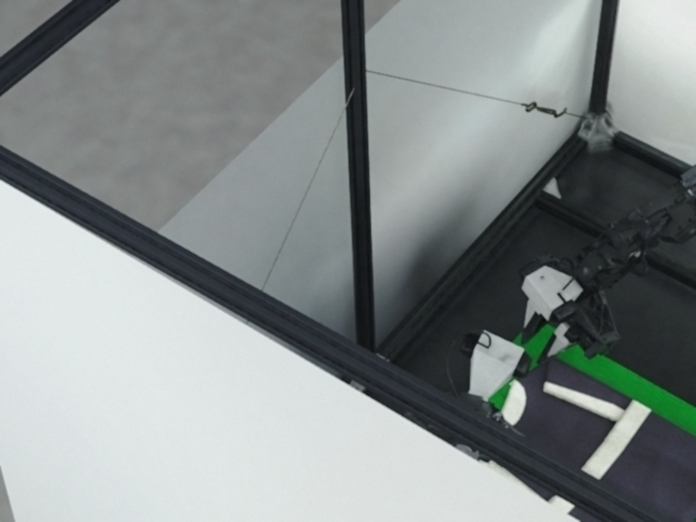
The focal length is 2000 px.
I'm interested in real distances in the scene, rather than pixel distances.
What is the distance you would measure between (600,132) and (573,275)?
0.558 meters

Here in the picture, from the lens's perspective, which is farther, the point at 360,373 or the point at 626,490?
the point at 626,490

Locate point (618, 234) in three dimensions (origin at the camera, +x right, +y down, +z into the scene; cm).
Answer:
(34.7, -3.4, 256.4)

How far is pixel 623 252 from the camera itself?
8.383 ft

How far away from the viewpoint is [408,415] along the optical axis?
252.1 cm

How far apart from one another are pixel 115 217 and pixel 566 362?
1223 millimetres

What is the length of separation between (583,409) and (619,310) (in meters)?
0.254

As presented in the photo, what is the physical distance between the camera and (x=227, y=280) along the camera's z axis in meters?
1.607

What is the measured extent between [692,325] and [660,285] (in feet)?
0.282

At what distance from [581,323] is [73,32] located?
3.301ft

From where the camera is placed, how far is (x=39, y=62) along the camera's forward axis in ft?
5.884

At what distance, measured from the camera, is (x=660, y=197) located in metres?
2.550

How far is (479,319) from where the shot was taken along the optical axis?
2.899 m

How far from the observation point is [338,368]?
1.565m

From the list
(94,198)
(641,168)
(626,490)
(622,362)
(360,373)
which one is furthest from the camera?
(641,168)

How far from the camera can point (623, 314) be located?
9.517 ft

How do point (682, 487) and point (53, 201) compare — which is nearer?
point (53, 201)

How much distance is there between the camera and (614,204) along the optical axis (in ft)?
9.965

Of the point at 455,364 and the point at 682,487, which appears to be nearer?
the point at 682,487

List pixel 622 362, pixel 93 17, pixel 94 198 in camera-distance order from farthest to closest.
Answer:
pixel 622 362 → pixel 93 17 → pixel 94 198

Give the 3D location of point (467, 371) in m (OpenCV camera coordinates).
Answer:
(0.169, 0.156, 2.839)

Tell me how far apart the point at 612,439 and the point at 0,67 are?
3.864ft

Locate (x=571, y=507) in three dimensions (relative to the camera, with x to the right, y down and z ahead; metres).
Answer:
(0.289, 0.320, 2.588)
